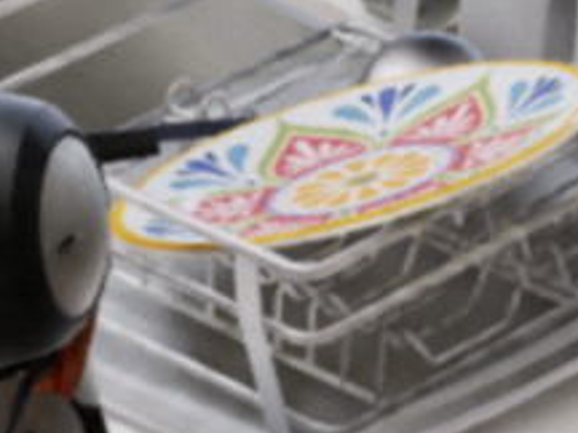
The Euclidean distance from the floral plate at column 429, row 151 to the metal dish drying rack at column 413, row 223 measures 14 centimeters.
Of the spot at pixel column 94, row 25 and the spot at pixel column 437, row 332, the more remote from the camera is the spot at pixel column 94, row 25.
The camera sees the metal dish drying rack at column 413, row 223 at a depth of 263 centimeters.
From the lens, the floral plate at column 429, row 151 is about 277 centimeters away.
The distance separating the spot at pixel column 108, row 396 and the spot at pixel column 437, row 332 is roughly 18 centimeters.
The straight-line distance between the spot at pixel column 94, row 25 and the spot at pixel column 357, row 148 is 51 centimeters.
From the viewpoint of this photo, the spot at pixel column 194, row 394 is 273 centimeters away.
